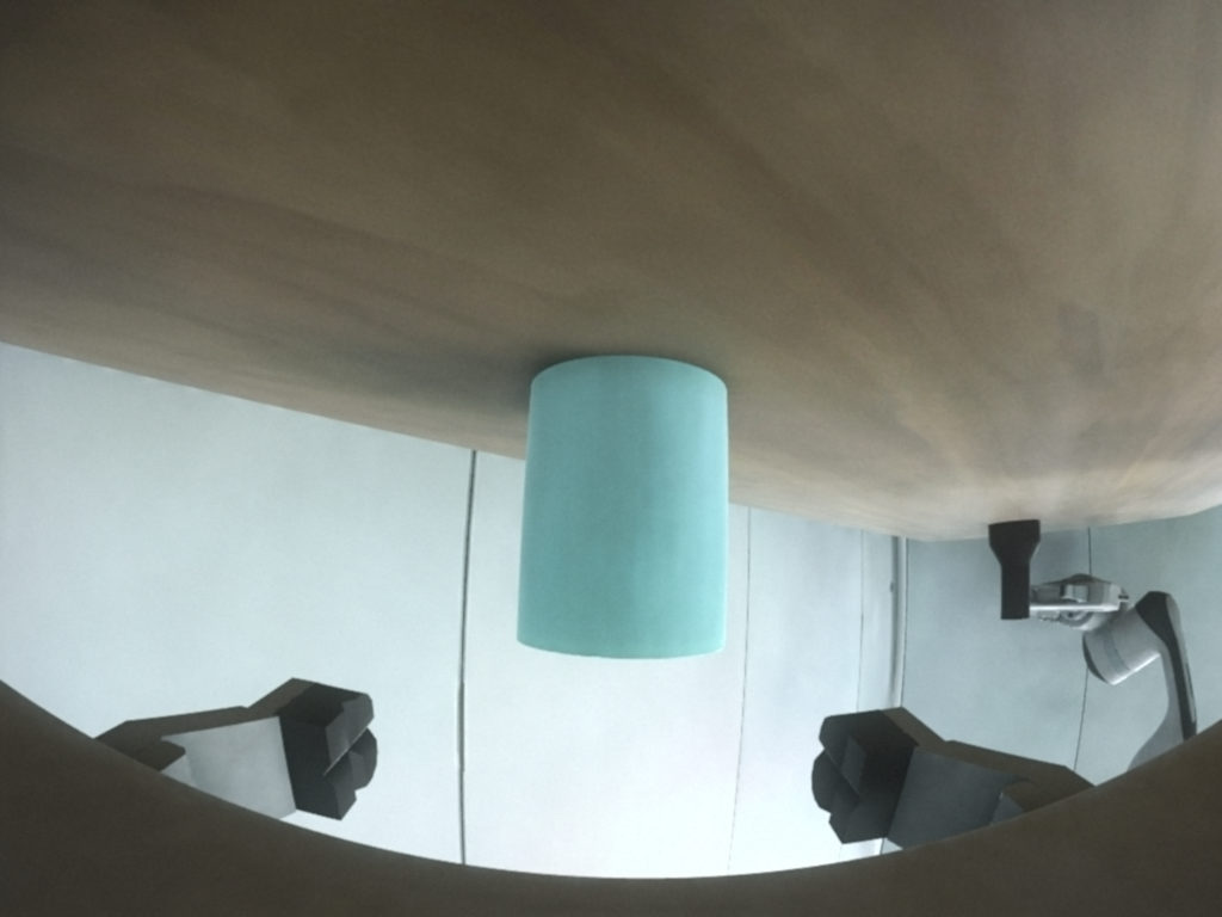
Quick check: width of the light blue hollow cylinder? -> Roughly 5.9 centimetres.
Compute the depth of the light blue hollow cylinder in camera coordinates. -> Roughly 13.9 centimetres.
